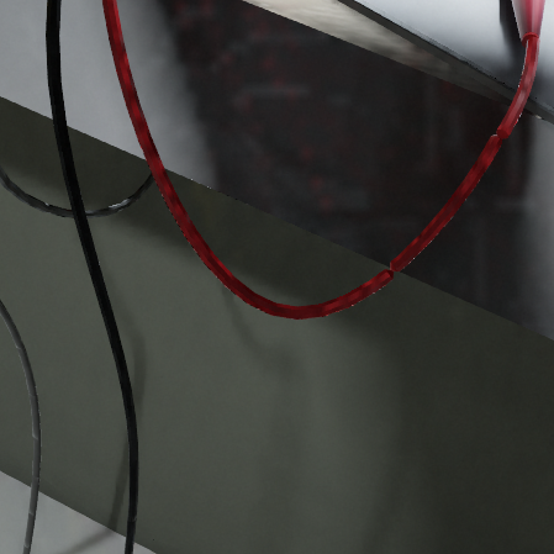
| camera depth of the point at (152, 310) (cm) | 54 |
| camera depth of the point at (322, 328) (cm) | 49 |
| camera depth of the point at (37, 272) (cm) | 57 |
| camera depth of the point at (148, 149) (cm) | 22 |
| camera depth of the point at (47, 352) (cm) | 62 |
